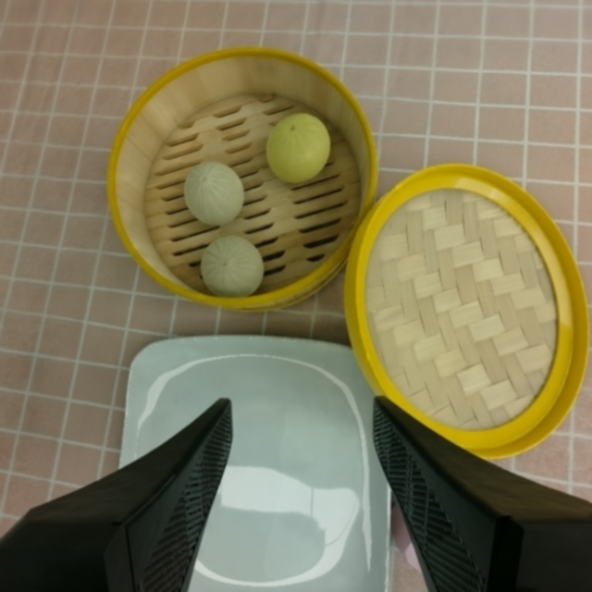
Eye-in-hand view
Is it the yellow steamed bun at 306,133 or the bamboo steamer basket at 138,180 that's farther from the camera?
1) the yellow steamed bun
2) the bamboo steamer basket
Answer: 2
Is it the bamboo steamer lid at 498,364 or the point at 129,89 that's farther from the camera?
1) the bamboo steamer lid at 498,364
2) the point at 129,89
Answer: 2
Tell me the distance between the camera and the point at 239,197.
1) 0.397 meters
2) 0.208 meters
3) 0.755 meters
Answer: 2
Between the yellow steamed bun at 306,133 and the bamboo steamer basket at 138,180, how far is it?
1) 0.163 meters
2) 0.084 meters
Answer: 1
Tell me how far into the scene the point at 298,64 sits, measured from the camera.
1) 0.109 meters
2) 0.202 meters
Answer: 2
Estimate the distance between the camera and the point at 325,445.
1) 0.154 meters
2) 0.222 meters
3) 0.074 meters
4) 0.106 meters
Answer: 2
